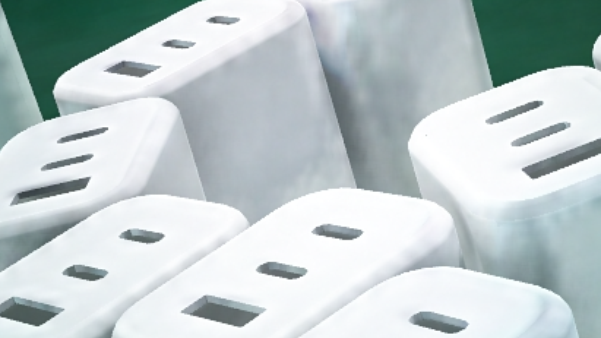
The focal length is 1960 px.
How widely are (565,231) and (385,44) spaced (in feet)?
0.352

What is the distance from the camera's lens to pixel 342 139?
0.352 meters

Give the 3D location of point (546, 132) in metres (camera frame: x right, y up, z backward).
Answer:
(0.033, 0.005, -0.261)

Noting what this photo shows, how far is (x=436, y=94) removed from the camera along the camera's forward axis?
0.349 m

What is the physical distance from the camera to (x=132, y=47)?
0.346m

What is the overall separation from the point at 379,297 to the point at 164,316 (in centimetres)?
2.9

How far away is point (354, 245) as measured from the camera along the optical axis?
245 mm

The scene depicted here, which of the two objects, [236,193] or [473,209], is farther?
[236,193]

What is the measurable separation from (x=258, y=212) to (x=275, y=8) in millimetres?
36

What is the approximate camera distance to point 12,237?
11.18 inches

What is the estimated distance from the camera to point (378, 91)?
1.131 ft

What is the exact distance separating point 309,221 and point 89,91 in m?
0.084

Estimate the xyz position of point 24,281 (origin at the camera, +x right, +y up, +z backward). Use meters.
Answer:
(-0.037, -0.015, -0.265)

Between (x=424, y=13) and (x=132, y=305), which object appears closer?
(x=132, y=305)

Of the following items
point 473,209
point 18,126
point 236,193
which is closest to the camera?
point 473,209

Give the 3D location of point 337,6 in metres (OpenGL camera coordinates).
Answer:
(0.006, 0.028, -0.340)

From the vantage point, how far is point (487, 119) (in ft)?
0.884

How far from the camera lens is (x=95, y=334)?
0.245 meters

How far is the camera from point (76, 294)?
0.839ft

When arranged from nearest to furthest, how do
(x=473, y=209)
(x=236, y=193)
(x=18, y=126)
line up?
(x=473, y=209) → (x=236, y=193) → (x=18, y=126)

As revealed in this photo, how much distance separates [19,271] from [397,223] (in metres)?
0.055

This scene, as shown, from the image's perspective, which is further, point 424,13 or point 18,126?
point 18,126

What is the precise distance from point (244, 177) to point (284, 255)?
0.087 meters
